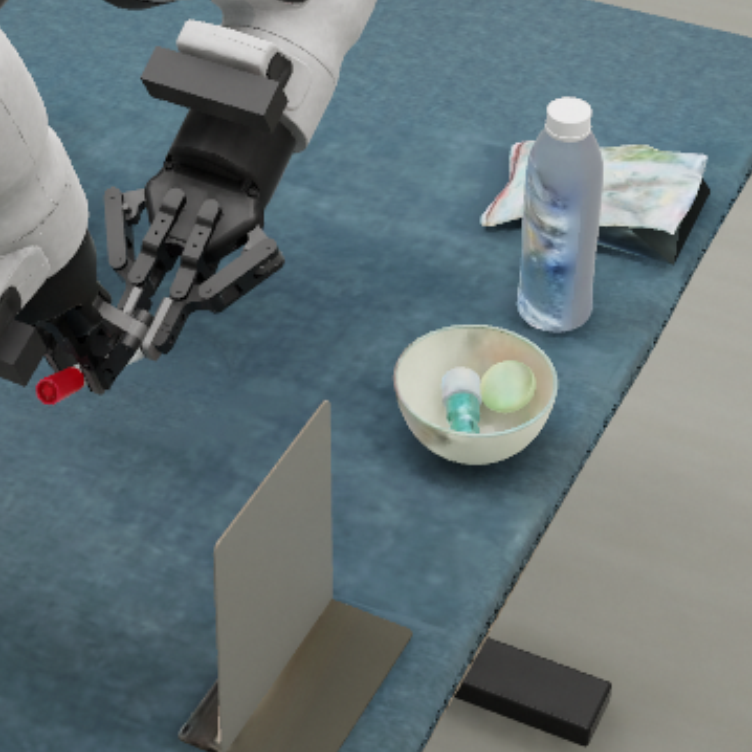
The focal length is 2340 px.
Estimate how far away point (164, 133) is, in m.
1.968
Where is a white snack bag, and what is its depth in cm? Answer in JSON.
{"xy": [671, 185], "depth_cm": 181.7}
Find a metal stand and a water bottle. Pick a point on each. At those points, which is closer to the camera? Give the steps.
Metal stand: pixel (267, 686), depth ≈ 148.7 cm
Water bottle: pixel (570, 168), depth ≈ 165.6 cm
Compare the depths: 148.7 < 165.6
Answer: metal stand
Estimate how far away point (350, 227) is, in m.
1.859
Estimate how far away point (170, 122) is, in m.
1.979
